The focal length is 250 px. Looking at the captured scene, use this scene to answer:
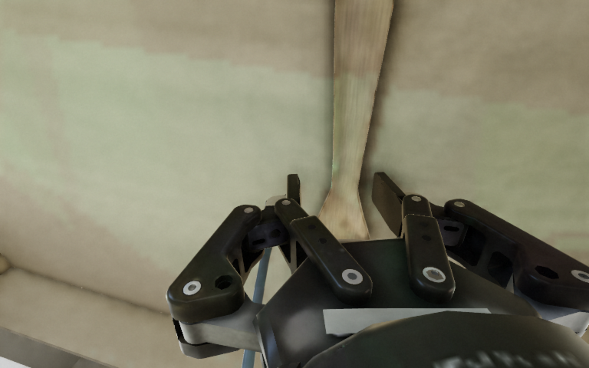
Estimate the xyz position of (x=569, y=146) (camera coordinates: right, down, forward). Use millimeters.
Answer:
(151, -20, 138)

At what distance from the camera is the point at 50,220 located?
1.024 ft

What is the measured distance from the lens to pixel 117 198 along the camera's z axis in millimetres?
256

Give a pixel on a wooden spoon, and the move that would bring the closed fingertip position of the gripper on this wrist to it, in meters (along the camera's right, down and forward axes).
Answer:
(340,216), offset (0.008, 0.024, 0.018)

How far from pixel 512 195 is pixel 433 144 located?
63 mm

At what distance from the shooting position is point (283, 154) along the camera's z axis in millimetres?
183

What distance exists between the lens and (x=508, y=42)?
0.12 meters

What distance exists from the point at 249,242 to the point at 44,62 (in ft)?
0.70

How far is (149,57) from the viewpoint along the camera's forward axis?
0.17m

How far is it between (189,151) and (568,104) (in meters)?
0.24

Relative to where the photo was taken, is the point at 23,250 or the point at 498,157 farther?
the point at 23,250

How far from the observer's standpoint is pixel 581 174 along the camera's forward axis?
14.4cm

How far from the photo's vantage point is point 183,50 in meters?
0.16

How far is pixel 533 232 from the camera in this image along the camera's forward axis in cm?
17.1

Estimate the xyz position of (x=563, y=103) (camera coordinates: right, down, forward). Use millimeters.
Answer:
(137, -41, 128)

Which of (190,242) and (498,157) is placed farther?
(190,242)

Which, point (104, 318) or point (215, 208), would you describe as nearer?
point (215, 208)

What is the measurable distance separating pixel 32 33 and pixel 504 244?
1.005ft
